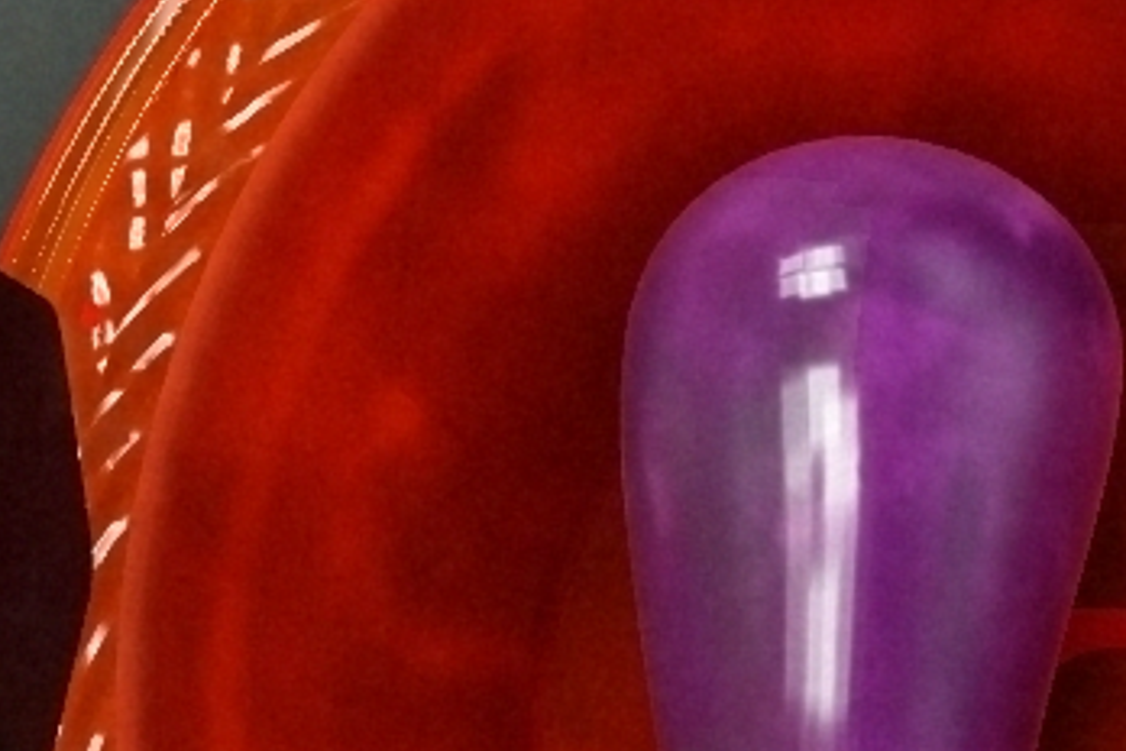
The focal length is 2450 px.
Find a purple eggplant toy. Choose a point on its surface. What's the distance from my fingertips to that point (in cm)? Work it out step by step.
Where the fingertips would meet: pixel (774, 427), depth ≈ 8.2 cm
Purple eggplant toy: pixel (820, 370), depth ≈ 17.4 cm
Ahead = object depth − fingertip depth = 17.4 − 8.2 = 9.2 cm
Right of the fingertips ≈ 1.1 cm
Down from the fingertips ≈ 0.0 cm
Straight-line distance = √(ahead² + right² + down²) = √(9.2² + 1.1² + 0.0²) = 9.3 cm
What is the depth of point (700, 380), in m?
0.179
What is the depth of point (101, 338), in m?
0.162
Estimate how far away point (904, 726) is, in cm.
17.4
